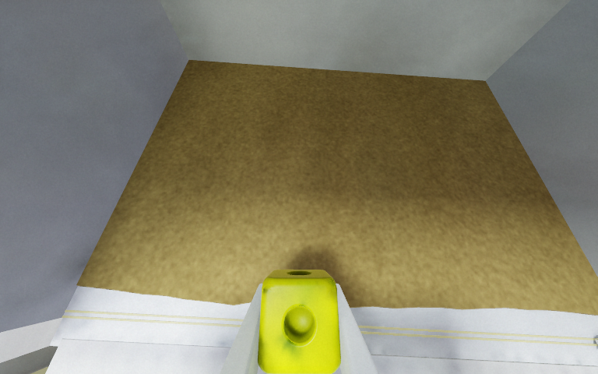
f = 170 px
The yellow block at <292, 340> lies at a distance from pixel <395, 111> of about 276 millimetres.
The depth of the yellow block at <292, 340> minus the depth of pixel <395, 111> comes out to -166 millimetres.
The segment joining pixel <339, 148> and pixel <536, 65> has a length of 268 millimetres.
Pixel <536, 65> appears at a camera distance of 217 millimetres.
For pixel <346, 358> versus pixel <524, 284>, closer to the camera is pixel <346, 358>.
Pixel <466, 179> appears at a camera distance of 202 millimetres.
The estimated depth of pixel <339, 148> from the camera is 213 millimetres.
